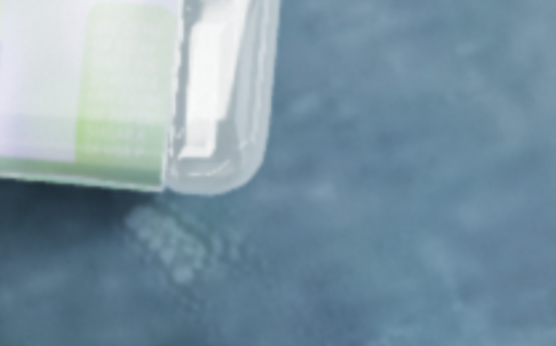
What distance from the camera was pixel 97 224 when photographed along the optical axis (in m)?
0.17

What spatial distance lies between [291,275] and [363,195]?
27 millimetres

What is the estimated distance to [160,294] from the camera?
0.574 ft

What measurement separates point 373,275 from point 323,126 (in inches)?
1.57

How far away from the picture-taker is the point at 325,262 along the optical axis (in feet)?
0.60

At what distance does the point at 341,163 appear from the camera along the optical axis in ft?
0.60

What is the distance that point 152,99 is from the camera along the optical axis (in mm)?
123

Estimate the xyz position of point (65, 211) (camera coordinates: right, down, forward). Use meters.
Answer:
(-0.054, 0.010, 0.172)

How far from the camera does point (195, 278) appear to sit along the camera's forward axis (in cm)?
17.7

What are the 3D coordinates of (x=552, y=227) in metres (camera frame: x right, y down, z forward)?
(0.068, 0.014, 0.191)

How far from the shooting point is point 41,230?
17.1 cm

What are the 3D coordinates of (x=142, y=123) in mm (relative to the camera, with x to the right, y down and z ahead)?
(-24, -9, 123)

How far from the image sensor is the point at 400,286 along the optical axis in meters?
0.18

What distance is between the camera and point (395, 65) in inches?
7.38
